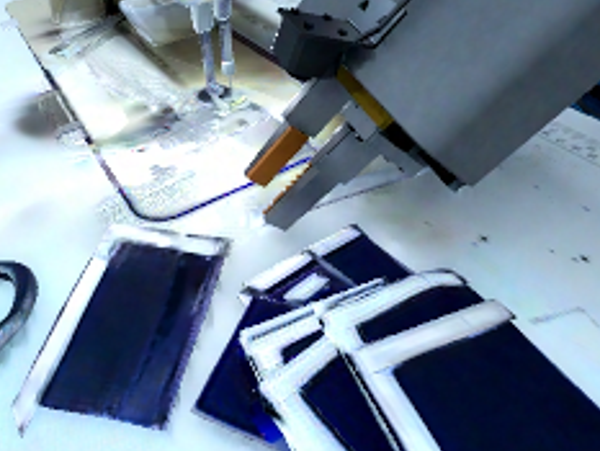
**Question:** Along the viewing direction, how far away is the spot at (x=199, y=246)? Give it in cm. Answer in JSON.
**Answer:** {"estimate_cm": 24.7}

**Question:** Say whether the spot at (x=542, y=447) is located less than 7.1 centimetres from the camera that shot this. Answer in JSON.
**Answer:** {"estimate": false}

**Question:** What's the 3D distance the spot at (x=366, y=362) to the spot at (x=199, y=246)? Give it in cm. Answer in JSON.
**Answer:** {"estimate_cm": 11.0}

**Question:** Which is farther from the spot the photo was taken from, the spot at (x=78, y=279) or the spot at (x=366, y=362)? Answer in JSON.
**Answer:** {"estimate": "spot at (x=78, y=279)"}

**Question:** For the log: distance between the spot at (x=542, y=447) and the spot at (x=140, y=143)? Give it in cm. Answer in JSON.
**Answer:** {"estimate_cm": 28.1}

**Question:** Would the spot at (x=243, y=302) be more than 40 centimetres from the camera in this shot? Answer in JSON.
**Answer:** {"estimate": false}

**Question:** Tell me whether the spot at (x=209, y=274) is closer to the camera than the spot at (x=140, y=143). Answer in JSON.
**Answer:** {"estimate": true}

